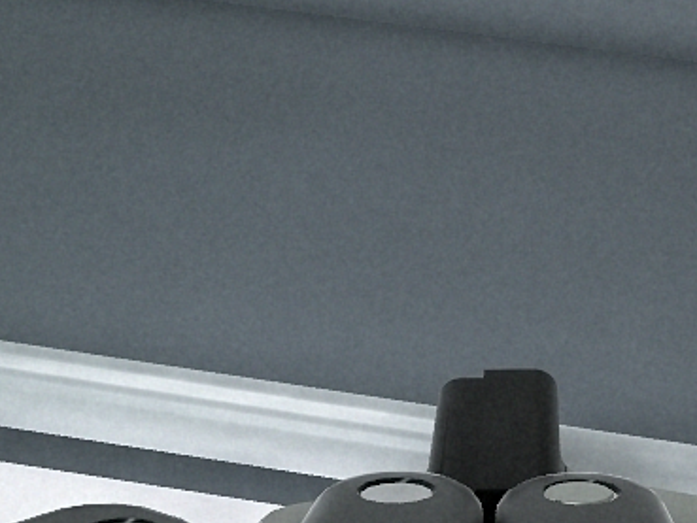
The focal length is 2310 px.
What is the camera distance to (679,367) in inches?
9.72

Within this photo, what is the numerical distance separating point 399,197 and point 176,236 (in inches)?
1.05

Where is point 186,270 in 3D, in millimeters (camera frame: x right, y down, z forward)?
(-18, 1, 263)

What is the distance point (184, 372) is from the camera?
22.0 centimetres

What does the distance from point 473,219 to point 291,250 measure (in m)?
0.022

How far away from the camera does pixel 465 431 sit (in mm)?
185

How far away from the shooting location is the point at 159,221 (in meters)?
0.271

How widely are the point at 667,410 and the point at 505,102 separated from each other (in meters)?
0.062

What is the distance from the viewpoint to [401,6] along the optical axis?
30.4 centimetres

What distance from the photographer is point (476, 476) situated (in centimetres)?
17.1

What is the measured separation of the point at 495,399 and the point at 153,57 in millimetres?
122

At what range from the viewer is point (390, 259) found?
264 millimetres

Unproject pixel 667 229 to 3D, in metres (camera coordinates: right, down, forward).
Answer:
(0.037, -0.004, 0.267)

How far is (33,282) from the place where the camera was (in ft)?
0.860

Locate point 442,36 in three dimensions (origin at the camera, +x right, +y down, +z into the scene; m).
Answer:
(0.012, -0.029, 0.303)

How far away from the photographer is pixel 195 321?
0.256 metres
